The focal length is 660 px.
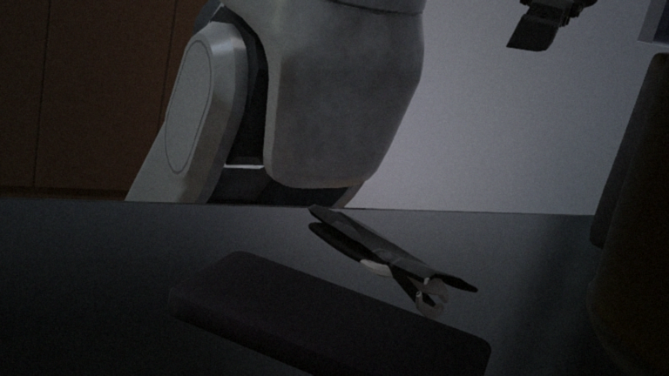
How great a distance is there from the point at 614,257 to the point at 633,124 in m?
0.095

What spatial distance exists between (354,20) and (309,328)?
366 mm

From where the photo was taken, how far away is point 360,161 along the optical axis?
70.8cm

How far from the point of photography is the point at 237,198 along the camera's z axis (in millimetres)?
1031

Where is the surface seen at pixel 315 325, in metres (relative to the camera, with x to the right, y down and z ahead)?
(-0.010, 0.072, 0.345)

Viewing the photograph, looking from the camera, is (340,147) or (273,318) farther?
(340,147)

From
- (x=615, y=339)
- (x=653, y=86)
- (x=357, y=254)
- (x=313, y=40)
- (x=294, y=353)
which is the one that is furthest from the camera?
(x=313, y=40)

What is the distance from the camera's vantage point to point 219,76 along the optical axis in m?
0.662

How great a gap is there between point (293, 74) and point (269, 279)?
0.285m

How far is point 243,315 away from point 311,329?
3.6 cm

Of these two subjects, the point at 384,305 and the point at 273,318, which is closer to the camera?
the point at 273,318

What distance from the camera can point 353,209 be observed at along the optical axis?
59.6cm

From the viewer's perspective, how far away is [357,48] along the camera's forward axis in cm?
62.8

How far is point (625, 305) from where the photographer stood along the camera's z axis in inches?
14.49

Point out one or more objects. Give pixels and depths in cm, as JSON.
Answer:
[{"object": "black phone", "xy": [377, 338], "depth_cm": 34.6}]

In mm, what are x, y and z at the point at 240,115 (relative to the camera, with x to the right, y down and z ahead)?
(-96, -74, 674)

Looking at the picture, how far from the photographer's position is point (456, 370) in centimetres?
33.2

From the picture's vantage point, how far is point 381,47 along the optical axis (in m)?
0.642
